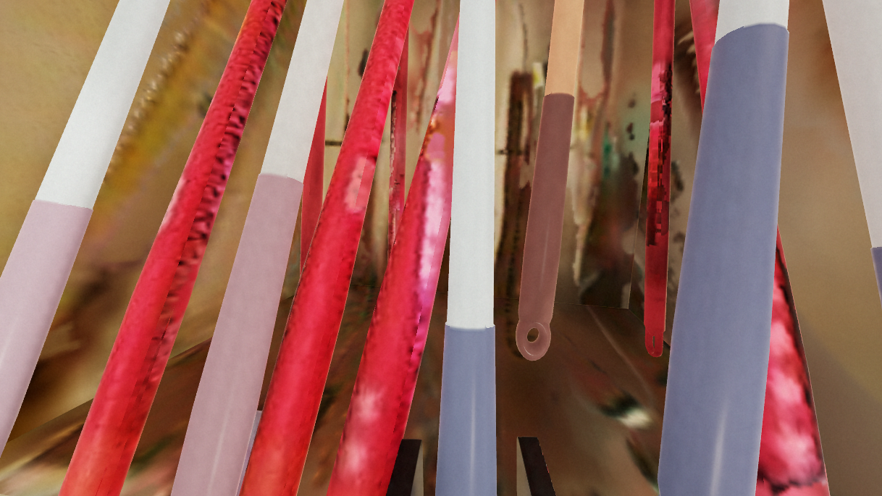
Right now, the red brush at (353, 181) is 11.8 centimeters from the gripper tips.
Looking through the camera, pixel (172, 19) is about 19.5 centimeters away.
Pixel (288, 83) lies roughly 16.9 centimeters from the fingertips.
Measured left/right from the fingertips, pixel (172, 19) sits 19.6 centimeters left.
